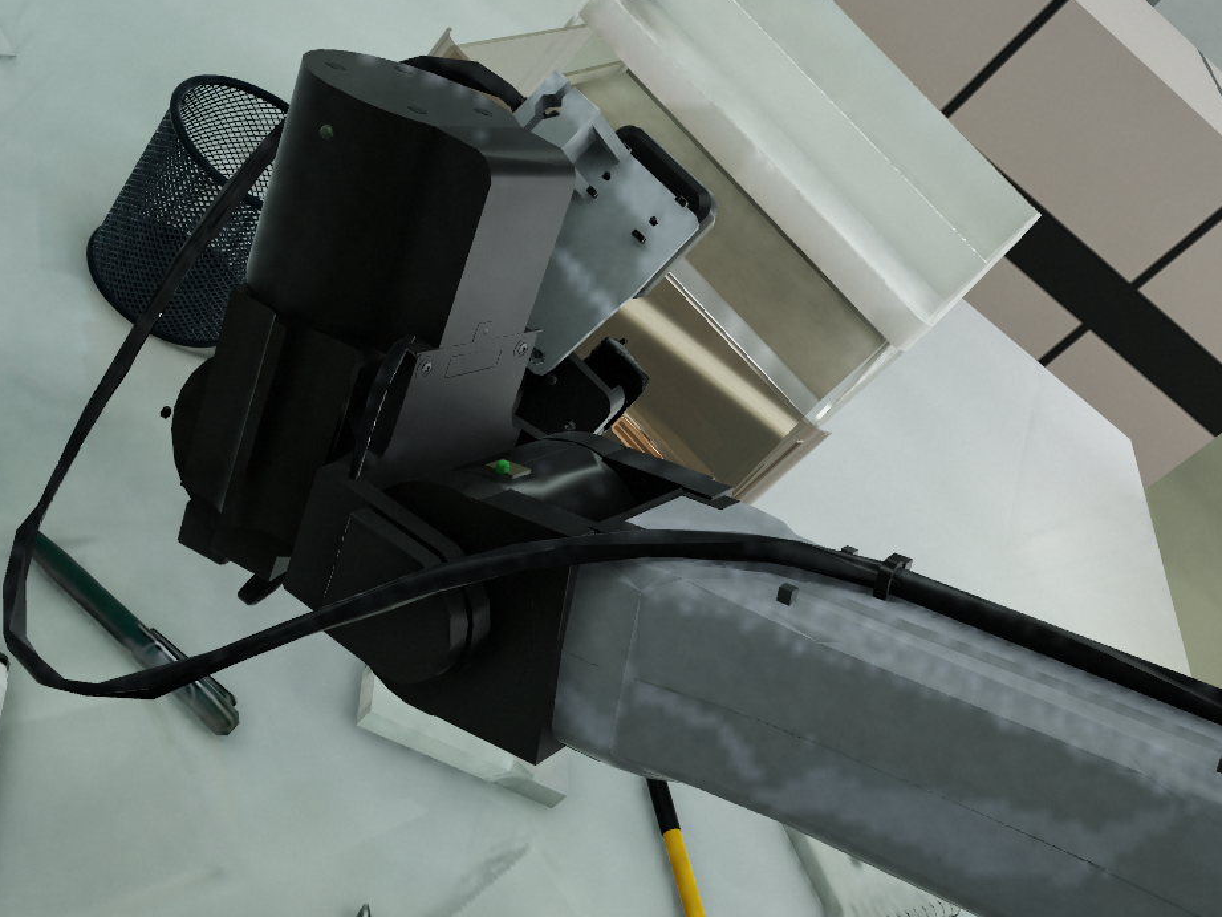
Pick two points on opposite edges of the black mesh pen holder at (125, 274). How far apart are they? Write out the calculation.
Real span ~ 11.4 cm
Edge pixels: (96, 286), (245, 81)
Span in pixels = sqrt((245 - 96)**2 + (286 - 81)**2) = 253 px
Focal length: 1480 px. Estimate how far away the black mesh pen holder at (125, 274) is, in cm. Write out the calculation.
Distance = focal length * real span / span in pixels = 1480 * 11.4 / 253 = 66.7 cm
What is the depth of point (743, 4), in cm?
80.4
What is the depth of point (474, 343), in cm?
36.9
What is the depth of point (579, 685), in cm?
33.4
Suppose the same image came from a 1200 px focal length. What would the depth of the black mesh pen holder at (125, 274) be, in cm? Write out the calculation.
Distance = focal length * real span / span in pixels = 1200 * 11.4 / 253 = 54.1 cm
